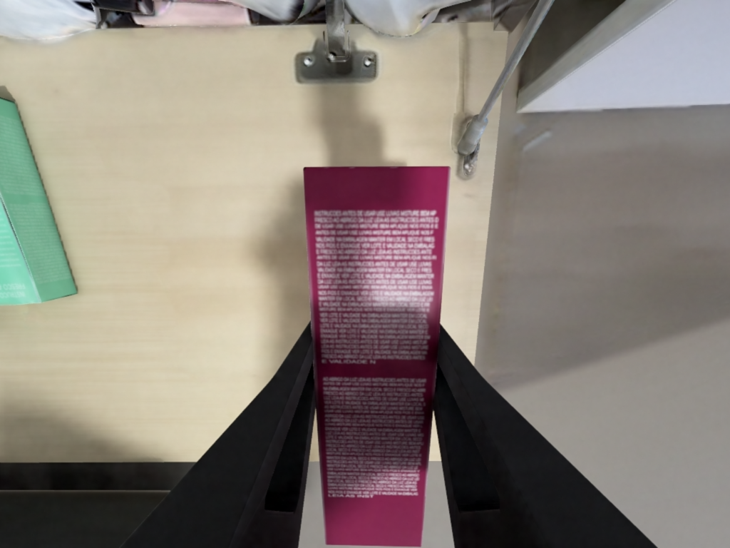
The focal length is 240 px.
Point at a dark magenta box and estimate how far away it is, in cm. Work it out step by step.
Pixel: (380, 312)
Edge pixels: (313, 356), (437, 356)
Apparent size = 437 − 313 = 124 px
Actual size ≈ 4.8 cm
Depth = focal length × actual size ÷ apparent size = 240 × 4.8 ÷ 124 = 9.3 cm
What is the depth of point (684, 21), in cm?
12.5
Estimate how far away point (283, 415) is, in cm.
6.3
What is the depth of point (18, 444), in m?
0.289
